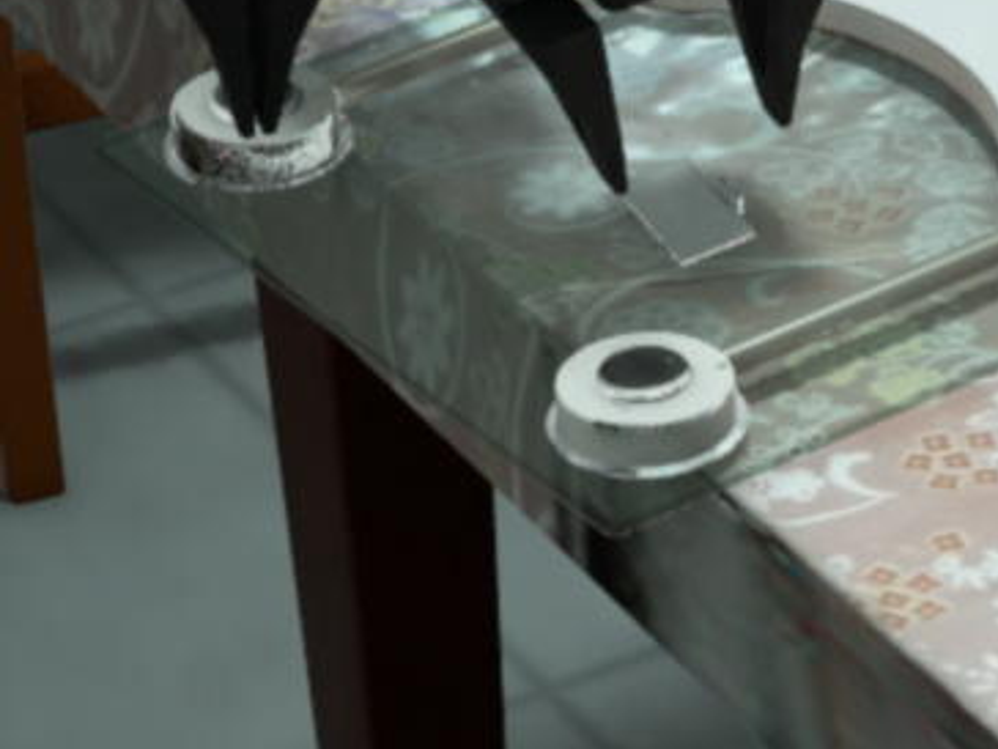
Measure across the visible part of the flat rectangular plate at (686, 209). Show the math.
Physical size ≈ 2.8 cm
Edges: (647, 226), (736, 189)
Size in pixels = √((736 − 647)² + (226 − 189)²) = 96 px
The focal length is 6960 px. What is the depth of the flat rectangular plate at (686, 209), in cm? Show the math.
Distance from the camera = focal length × physical size ÷ size in pixels = 6960 × 2.8 ÷ 96 = 203.0 cm
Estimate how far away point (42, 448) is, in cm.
327.6
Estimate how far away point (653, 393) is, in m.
1.861
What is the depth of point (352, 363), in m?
2.512
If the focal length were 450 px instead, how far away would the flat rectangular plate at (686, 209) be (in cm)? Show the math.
Distance from the camera = focal length × physical size ÷ size in pixels = 450 × 2.8 ÷ 96 = 13.1 cm
